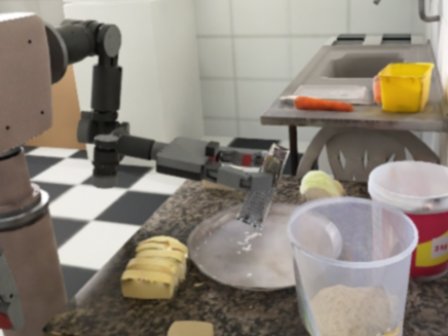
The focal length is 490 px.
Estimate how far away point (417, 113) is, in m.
1.381
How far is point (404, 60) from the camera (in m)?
2.094
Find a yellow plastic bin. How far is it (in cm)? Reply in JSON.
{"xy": [409, 95], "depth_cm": 137.4}
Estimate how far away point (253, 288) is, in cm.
93.6
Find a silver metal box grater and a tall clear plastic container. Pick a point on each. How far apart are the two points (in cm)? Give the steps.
Silver metal box grater: pixel (251, 212), depth ≈ 111.5 cm
Tall clear plastic container: pixel (338, 280), depth ≈ 71.4 cm
Difference in the image plane ≈ 12.5 cm
Depth difference = 111.5 - 71.4 = 40.1 cm
Distance = sqrt(difference in the image plane^2 + depth difference^2) = sqrt(12.5^2 + 40.1^2) = 42.0 cm
